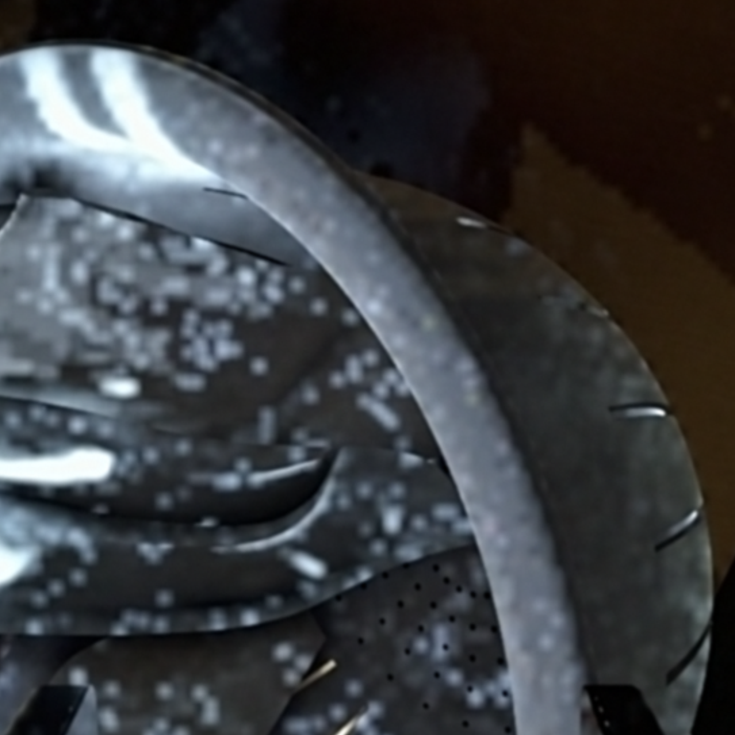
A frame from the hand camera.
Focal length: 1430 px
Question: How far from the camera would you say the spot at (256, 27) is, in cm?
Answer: 40.8 cm.

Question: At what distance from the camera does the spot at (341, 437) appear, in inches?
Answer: 17.2 in.

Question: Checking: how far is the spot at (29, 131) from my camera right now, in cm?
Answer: 30.7 cm.

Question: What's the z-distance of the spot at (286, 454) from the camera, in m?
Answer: 0.428 m.

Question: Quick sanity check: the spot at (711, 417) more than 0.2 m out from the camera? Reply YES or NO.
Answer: YES.

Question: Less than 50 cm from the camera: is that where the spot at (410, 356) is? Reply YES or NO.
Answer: YES.

